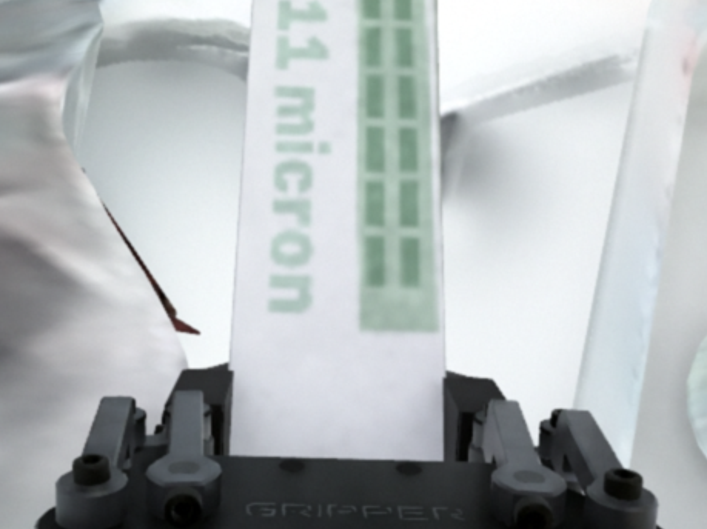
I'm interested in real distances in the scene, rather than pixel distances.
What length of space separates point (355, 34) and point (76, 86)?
0.100 meters

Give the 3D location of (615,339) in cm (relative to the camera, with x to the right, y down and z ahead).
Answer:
(8.8, 2.5, 27.9)

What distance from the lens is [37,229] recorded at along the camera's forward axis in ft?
0.755

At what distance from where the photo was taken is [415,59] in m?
0.231

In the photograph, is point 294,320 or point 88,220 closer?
point 294,320

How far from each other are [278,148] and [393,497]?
115 mm

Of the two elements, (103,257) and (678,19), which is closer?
(103,257)

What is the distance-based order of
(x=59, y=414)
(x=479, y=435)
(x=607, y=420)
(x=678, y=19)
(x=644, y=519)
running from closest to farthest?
(x=644, y=519), (x=479, y=435), (x=59, y=414), (x=607, y=420), (x=678, y=19)

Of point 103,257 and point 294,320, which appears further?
point 103,257

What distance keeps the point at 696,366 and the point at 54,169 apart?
243 millimetres

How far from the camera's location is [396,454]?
19.4 cm

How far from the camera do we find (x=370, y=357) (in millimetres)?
202

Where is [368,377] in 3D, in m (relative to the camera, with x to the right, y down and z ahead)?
(0.004, 0.027, 0.200)

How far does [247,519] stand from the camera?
0.121m

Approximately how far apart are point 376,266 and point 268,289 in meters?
0.028

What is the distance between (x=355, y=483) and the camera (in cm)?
13.4

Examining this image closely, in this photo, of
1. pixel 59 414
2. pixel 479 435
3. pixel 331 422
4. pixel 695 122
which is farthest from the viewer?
pixel 695 122

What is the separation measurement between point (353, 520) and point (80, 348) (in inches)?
5.28

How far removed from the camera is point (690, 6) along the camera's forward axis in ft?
1.084

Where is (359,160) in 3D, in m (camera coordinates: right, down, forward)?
(0.002, -0.028, 0.219)

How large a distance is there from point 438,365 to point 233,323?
5.1cm

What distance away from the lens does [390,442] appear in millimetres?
195

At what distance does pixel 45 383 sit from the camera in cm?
22.5
